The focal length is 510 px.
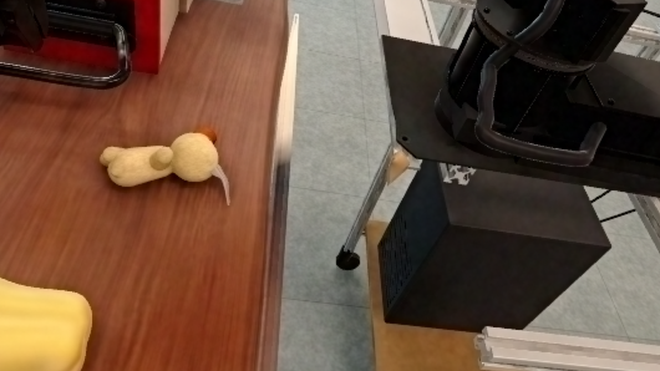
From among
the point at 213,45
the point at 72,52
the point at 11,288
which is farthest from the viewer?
the point at 213,45

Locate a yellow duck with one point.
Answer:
(194, 151)

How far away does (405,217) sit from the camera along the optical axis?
89.2 centimetres

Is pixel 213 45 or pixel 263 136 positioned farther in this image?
pixel 213 45

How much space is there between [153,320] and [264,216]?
94 millimetres

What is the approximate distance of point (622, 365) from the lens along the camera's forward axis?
35.7cm

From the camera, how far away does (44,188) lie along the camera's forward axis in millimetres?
318

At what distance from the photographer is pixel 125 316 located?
28.3cm

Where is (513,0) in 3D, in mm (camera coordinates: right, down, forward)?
(136, -138, 370)

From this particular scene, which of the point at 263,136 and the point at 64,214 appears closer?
the point at 64,214

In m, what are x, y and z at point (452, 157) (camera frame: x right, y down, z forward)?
(0.096, -0.024, 0.406)

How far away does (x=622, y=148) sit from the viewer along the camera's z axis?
403mm

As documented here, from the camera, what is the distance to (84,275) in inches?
11.45

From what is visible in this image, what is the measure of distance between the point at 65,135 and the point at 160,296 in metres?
0.139

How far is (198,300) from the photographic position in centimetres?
29.8

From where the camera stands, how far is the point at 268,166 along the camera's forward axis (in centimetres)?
37.3

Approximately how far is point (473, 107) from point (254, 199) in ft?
0.600

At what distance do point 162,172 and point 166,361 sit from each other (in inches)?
4.47
